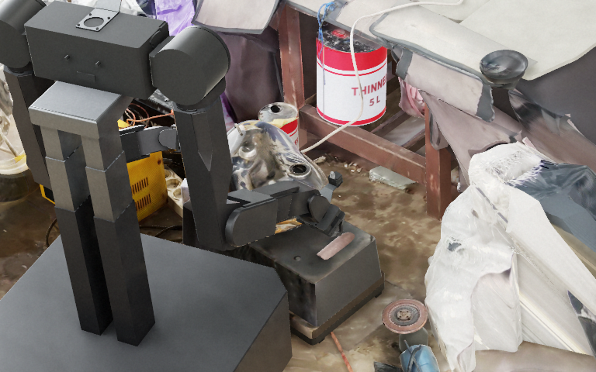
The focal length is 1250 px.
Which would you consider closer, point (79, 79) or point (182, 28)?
point (79, 79)

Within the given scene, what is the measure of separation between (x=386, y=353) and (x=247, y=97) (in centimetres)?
101.8

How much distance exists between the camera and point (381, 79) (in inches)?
136.66

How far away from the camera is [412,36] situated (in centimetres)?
306.7

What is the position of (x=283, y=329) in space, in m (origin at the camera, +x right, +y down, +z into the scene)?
(-0.033, 0.331, 2.876)

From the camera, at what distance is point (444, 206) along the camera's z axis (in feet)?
11.108

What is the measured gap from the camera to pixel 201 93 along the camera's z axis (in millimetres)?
2354

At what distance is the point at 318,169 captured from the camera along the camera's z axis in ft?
10.514

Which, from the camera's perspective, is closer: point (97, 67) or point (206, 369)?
point (97, 67)

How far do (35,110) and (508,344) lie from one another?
127.2 cm

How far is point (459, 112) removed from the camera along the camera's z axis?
3040 mm

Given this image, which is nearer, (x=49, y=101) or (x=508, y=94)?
(x=49, y=101)

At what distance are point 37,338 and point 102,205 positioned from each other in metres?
0.437

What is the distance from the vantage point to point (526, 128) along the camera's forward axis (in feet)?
9.895

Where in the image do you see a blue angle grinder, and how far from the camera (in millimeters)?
[405,312], 2966 millimeters

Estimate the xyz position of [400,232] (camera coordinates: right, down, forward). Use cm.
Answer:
(27.5, 12.5, 337.2)

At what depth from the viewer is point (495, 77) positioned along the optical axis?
9.474ft

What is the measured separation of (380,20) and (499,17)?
29.8 centimetres
